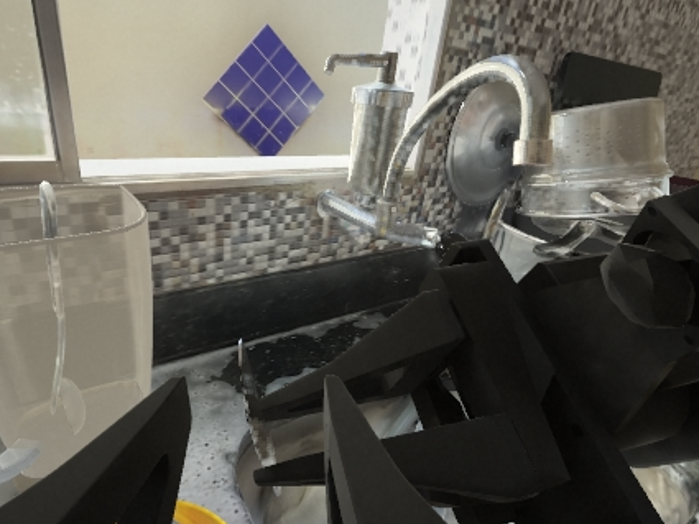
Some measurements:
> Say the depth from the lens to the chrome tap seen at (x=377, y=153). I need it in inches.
approximately 18 inches
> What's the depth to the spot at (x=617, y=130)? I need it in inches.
approximately 23 inches
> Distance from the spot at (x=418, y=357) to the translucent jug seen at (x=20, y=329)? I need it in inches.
approximately 11 inches
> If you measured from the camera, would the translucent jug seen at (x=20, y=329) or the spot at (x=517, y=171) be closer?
the translucent jug seen at (x=20, y=329)
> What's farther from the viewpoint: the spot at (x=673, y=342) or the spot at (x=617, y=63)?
the spot at (x=617, y=63)
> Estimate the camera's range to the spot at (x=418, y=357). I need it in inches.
approximately 5 inches
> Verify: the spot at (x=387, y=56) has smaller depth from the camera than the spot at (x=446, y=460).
no
